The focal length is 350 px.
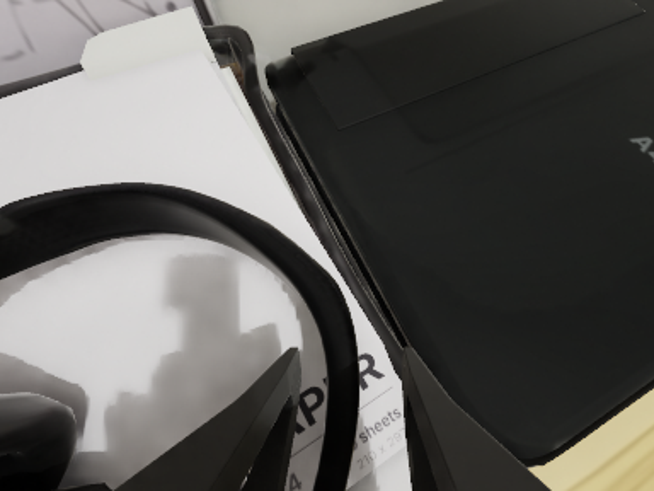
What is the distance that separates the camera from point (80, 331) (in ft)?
0.604

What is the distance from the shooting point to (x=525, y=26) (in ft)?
0.901

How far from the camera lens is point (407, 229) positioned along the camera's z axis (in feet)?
0.666

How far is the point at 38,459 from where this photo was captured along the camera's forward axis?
0.146 m

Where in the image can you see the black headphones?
[87, 222]

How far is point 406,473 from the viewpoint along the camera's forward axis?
15.5 centimetres

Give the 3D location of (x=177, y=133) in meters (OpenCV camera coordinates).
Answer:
(-0.088, -0.068, 0.225)

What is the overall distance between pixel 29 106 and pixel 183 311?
0.168 metres

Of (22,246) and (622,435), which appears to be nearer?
(22,246)

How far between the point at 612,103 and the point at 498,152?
10.4 cm

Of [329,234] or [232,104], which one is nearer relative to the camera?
[329,234]

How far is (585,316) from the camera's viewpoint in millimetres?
171

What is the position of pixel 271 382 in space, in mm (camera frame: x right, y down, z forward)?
(-14, 36, 94)

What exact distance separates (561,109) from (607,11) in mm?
136

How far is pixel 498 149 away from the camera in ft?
0.733

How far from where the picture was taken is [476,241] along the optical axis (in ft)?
0.642

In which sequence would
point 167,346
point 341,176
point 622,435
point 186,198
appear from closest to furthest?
point 186,198, point 167,346, point 341,176, point 622,435

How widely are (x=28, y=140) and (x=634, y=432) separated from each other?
494 millimetres
